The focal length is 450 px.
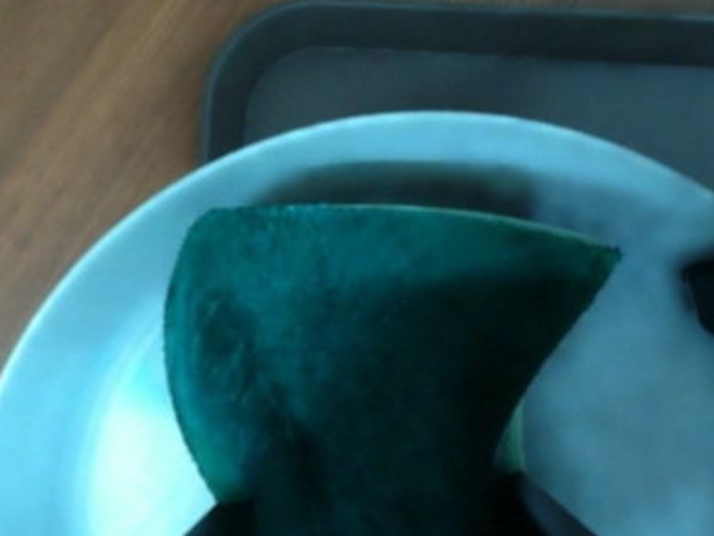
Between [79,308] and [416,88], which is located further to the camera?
[416,88]

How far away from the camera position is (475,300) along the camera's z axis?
0.070 metres

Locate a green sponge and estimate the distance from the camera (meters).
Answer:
(357, 410), 0.074 meters

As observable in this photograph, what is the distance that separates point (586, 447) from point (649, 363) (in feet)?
0.076

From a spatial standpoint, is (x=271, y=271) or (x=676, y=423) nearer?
(x=271, y=271)

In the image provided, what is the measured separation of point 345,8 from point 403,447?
17.8cm

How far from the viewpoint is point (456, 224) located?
68 mm

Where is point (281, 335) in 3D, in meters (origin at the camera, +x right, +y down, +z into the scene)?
(-0.012, 0.011, 0.073)

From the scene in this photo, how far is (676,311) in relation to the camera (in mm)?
98

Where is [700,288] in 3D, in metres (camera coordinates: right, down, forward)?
(0.067, 0.004, 0.088)

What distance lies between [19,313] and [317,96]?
167mm

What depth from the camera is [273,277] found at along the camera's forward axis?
7.1 centimetres

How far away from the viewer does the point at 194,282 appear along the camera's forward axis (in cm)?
7.1

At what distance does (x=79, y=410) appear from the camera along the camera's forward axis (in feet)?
0.346

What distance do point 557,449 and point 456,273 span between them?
0.192ft

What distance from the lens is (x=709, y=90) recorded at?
20.2 centimetres

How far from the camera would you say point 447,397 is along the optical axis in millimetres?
72

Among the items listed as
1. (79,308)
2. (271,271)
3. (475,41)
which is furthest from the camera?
(475,41)
